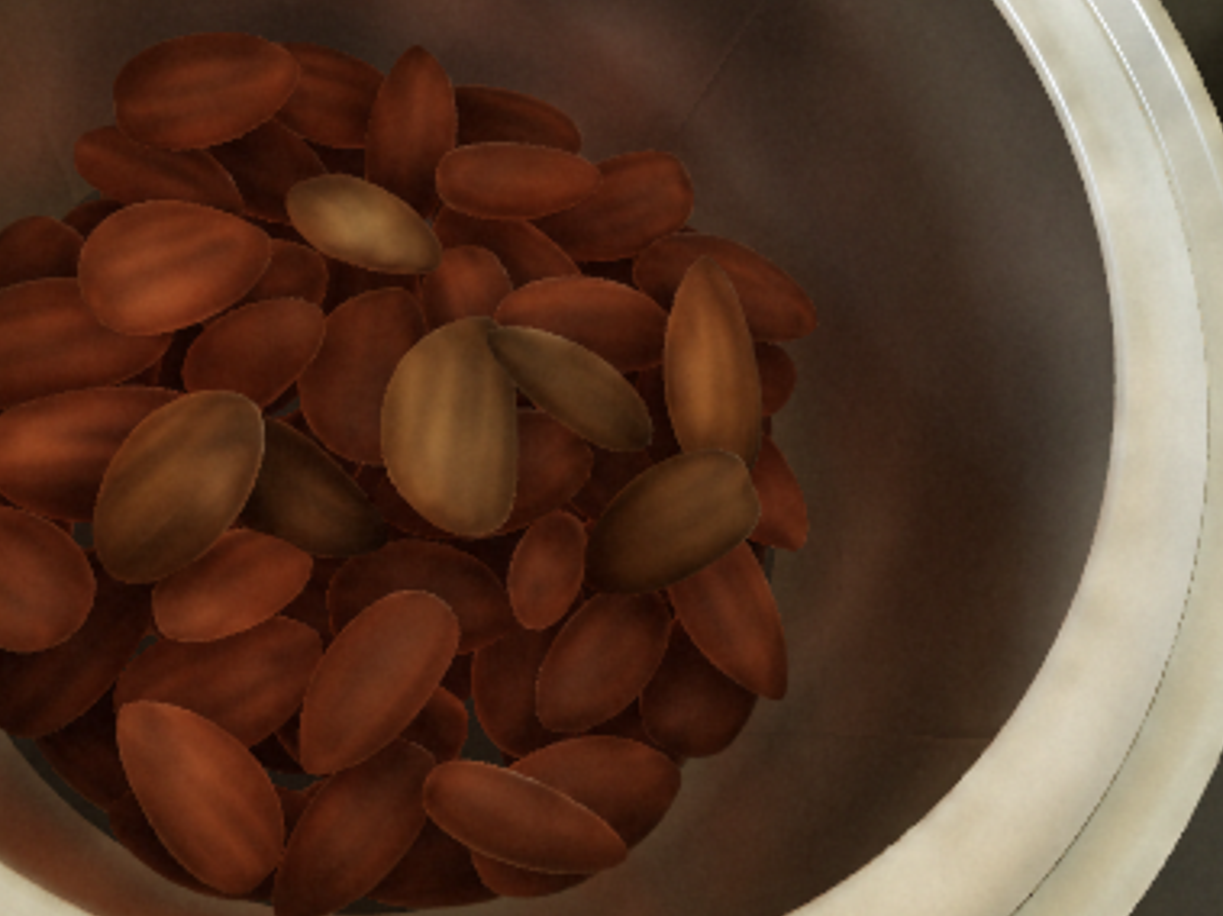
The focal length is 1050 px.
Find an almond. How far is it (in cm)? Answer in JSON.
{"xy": [185, 824], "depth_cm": 7.4}
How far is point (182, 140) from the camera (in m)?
0.089
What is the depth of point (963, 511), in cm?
7.9
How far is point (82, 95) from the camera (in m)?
0.091
